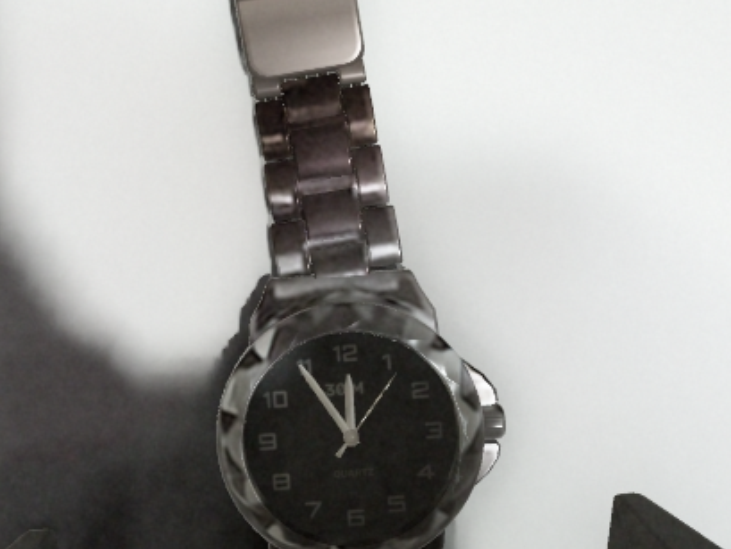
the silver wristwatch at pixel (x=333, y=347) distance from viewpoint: 14.4 centimetres
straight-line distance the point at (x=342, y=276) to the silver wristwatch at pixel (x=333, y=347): 1.2 centimetres
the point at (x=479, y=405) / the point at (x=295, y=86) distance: 5.8 centimetres
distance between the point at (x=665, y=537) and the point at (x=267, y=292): 7.2 centimetres
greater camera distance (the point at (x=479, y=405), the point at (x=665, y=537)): The point at (x=479, y=405)
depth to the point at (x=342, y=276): 14.6 centimetres
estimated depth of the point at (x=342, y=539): 14.6 centimetres
